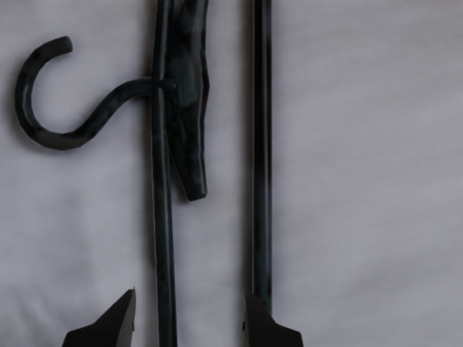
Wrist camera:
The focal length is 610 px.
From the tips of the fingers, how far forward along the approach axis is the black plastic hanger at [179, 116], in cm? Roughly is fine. 7 centimeters
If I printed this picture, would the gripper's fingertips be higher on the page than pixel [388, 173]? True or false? false
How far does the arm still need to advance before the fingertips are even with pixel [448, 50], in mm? 72 millimeters
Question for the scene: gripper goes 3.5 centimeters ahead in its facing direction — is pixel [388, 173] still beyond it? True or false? true
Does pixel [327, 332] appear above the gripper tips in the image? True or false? false
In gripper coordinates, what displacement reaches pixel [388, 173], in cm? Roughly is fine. 7 centimeters right, 2 centimeters up, 5 centimeters forward
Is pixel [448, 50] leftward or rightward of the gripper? right
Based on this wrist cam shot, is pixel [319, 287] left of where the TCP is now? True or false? false
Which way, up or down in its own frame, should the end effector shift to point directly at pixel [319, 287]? down
